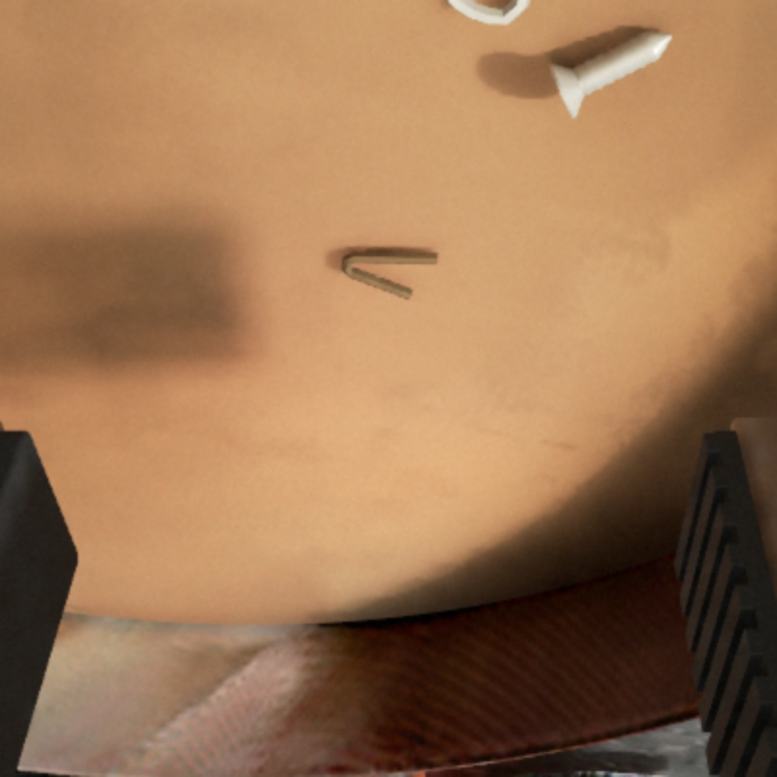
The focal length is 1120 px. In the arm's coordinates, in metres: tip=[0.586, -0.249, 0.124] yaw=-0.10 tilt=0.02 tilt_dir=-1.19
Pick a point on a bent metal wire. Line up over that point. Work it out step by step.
Bent metal wire: at (397, 288)
Spot straight below the gripper: (385, 279)
Error right in the image: about 0.001 m
Error up in the image: about -0.001 m
Image right, in the arm's axes = (cos(yaw), sin(yaw)) = (cos(-0.10), sin(-0.10)) = (0.995, -0.100)
Image up, in the arm's axes = (-sin(yaw), cos(yaw)) = (0.100, 0.995)
Move = error right * image right + error up * image up = 0.001 * (0.995, -0.100) + (-0.001) * (0.100, 0.995) = (0.001, -0.001) m
Target = tip + move = (0.586, -0.249) + (0.001, -0.001) = (0.587, -0.250) m
Length of the move = sqrt(0.001^2 + (-0.001)^2) = 0.001 m
Lined up before moving (within 0.02 m)? 0.001 < 0.02, so yes
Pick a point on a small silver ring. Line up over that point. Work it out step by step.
Small silver ring: at (500, 18)
Spot straight below the gripper: (385, 279)
Error right in the image: about 0.013 m
Error up in the image: about 0.034 m
Image right, in the arm's axes = (cos(yaw), sin(yaw)) = (cos(-0.10), sin(-0.10)) = (0.995, -0.100)
Image up, in the arm's axes = (-sin(yaw), cos(yaw)) = (0.100, 0.995)
Move = error right * image right + error up * image up = 0.013 * (0.995, -0.100) + 0.034 * (0.100, 0.995) = (0.016, 0.033) m
Target = tip + move = (0.586, -0.249) + (0.016, 0.033) = (0.602, -0.216) m
Length of the move = sqrt(0.016^2 + 0.033^2) = 0.037 m
Lined up before moving (within 0.02 m)? 0.037 >= 0.02, so no
